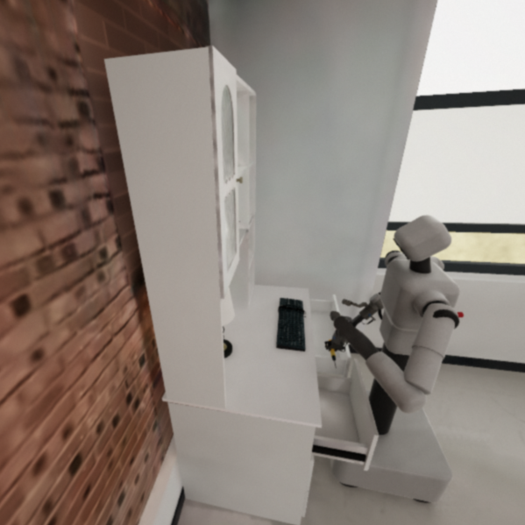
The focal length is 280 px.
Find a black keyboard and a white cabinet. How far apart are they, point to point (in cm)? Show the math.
Black keyboard: pixel (290, 338), depth ≈ 143.5 cm
White cabinet: pixel (228, 179), depth ≈ 87.7 cm
Difference across the image ≈ 70.8 cm
Depth difference = 143.5 - 87.7 = 55.8 cm
Straight-line distance = √(difference across the image² + depth difference²) = √(70.8² + 55.8²) = 90.1 cm
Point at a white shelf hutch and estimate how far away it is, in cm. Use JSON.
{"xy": [158, 131], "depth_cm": 71.4}
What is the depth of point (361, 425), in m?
1.181
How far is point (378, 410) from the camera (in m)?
1.448
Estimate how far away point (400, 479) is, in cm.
137.1
